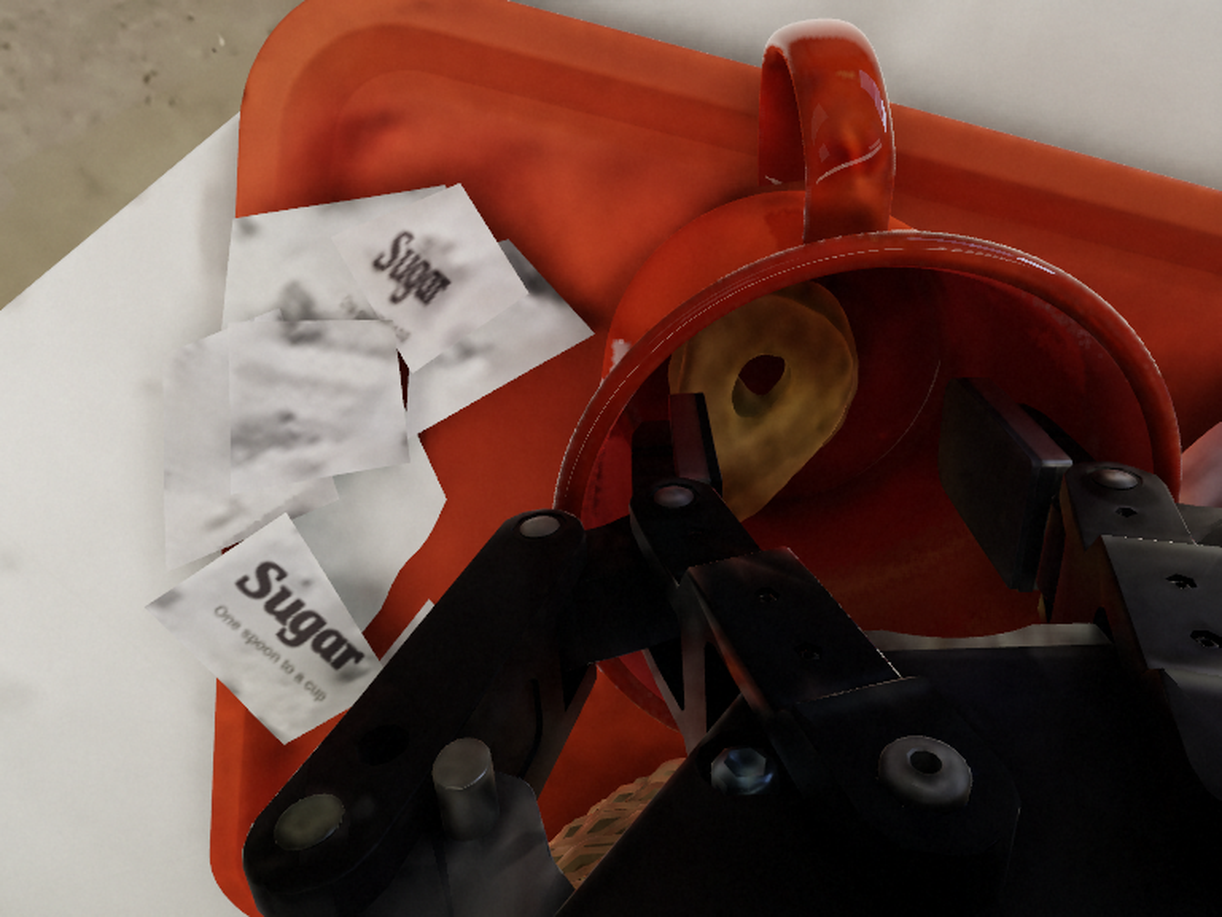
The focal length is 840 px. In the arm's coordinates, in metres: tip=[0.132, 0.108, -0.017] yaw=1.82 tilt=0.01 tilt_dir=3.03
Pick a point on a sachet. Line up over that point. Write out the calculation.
Sachet: at (334, 424)
Going straight down, the gripper lands at: (780, 367)
Error right in the picture ≈ -0.099 m
Error up in the picture ≈ -0.002 m
Picture right, in the arm's axes = (cos(yaw), sin(yaw)) = (cos(1.82), sin(1.82)) = (-0.247, 0.969)
Picture up, in the arm's axes = (-sin(yaw), cos(yaw)) = (-0.969, -0.247)
Move = error right · picture right + error up · picture up = -0.099 · (-0.247, 0.969) + (-0.002) · (-0.969, -0.247) = (0.026, -0.095) m
Target = tip + move = (0.132, 0.108) + (0.026, -0.095) = (0.158, 0.013) m
Distance to move = √(0.026² + (-0.095)²) = 0.098 m
Lined up to begin with (within 0.02 m)? 0.098 ≥ 0.02, so no
